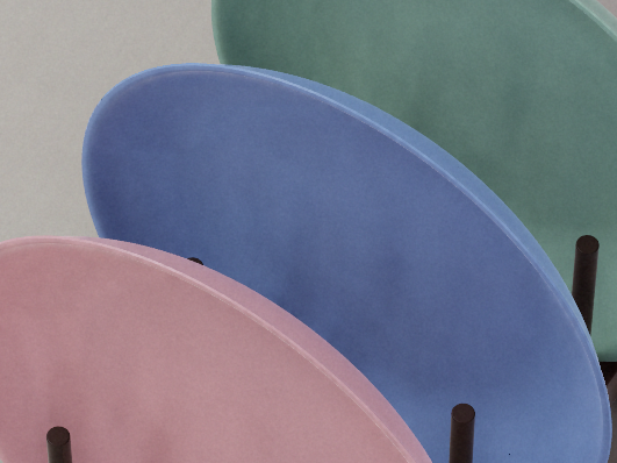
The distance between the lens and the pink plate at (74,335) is 1.45 meters.
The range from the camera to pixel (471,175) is 1.38 meters.
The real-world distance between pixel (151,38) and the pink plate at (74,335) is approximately 0.23 meters.
